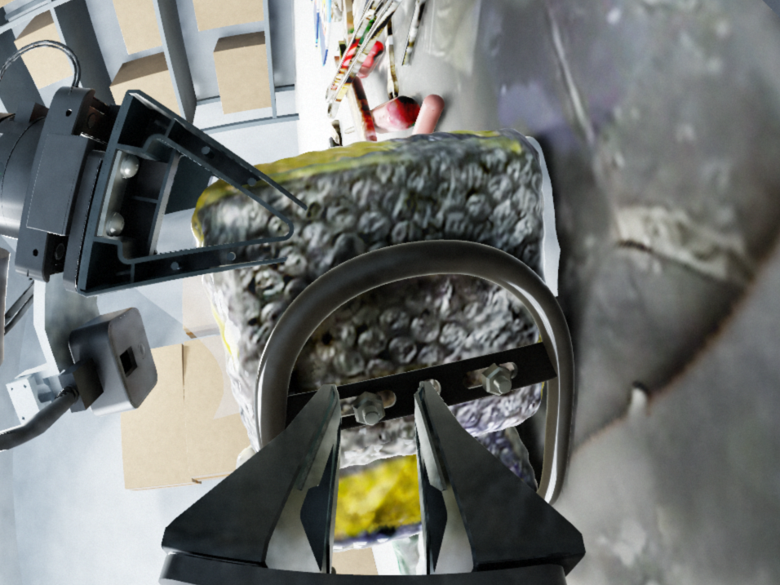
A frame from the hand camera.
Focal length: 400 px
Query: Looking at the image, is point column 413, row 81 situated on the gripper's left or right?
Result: right
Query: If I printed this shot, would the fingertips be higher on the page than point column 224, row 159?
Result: no
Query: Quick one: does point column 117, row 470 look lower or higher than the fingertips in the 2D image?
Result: lower
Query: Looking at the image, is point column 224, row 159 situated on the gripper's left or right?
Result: left
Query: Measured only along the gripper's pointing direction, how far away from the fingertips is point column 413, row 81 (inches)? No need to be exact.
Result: 10 inches
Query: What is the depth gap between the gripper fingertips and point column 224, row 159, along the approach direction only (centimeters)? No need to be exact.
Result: 3 centimeters
